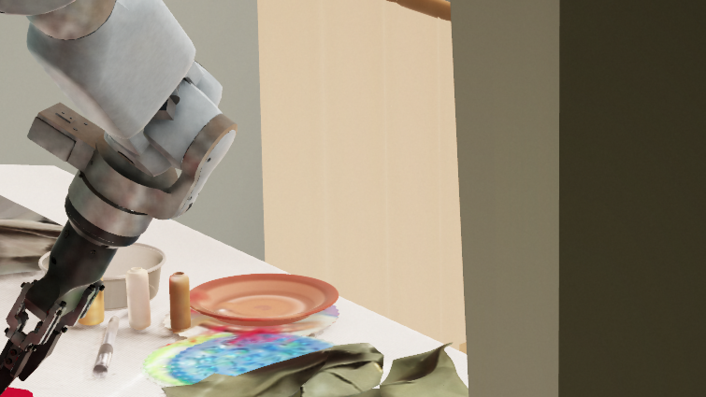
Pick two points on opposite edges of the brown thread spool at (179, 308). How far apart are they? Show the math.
Actual size ≈ 5.4 cm
Endpoints: (178, 271), (180, 329)
Apparent size = √((180 - 178)² + (329 - 271)²) = 58 px
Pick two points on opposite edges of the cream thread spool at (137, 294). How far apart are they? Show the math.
Actual size ≈ 5.8 cm
Endpoints: (136, 267), (140, 329)
Apparent size = √((140 - 136)² + (329 - 267)²) = 62 px
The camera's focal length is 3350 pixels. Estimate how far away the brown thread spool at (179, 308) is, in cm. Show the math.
Depth = focal length · actual size / apparent size = 3350 · 5.4 / 58 = 311.9 cm
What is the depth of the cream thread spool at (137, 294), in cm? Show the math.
Depth = focal length · actual size / apparent size = 3350 · 5.8 / 62 = 313.4 cm
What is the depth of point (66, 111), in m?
2.812
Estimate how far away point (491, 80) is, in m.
1.892
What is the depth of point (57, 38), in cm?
253.0
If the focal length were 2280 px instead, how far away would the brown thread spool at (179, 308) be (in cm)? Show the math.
Depth = focal length · actual size / apparent size = 2280 · 5.4 / 58 = 212.3 cm
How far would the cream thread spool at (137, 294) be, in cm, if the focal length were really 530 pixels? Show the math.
Depth = focal length · actual size / apparent size = 530 · 5.8 / 62 = 49.6 cm
